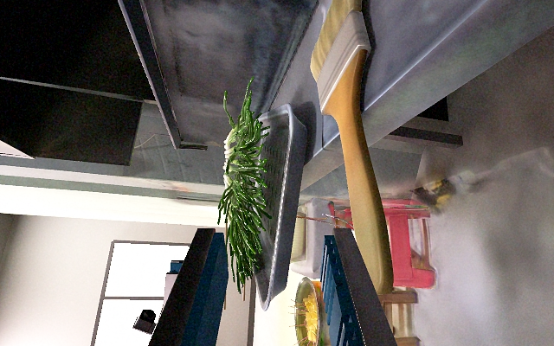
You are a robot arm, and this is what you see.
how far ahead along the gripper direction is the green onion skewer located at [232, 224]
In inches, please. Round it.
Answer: About 8 inches
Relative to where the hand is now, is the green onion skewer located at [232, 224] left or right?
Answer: Left
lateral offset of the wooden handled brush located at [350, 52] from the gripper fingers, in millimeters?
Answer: 43 millimeters right
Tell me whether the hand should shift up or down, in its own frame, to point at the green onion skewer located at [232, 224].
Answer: Down
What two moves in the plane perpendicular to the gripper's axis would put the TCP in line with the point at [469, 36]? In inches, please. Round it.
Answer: 3 inches right, 3 inches up
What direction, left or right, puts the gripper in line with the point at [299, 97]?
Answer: Right
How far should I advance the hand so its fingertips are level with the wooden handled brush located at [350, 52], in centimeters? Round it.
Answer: About 10 centimeters
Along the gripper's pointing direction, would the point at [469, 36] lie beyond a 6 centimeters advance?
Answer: No
